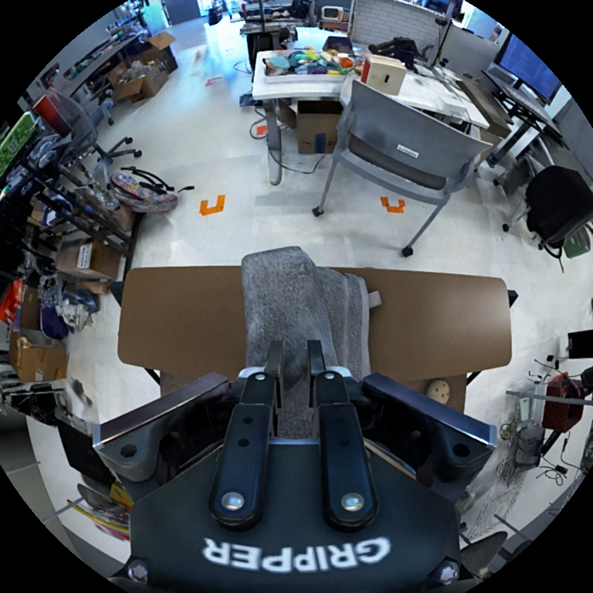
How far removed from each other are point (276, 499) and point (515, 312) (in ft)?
6.078

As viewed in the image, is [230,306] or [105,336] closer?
[230,306]

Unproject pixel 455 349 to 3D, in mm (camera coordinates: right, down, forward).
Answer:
(222, 74, 271)

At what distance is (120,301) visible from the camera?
1.027 feet

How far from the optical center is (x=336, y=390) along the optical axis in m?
0.082

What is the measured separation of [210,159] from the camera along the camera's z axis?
1.327m

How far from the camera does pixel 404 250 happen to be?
1.151 meters

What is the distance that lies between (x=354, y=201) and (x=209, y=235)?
845mm

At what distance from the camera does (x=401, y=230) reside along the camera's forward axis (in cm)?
121.3

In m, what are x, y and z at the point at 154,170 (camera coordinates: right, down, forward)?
(-1.046, -0.927, 1.329)

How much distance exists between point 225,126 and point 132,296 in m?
1.725

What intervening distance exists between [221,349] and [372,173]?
2.622 feet

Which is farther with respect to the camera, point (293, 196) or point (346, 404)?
point (293, 196)

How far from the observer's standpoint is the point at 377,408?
8.2cm

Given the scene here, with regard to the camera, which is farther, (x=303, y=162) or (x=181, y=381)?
(x=303, y=162)

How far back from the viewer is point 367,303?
0.257 meters

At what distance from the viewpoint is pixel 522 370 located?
1.033m

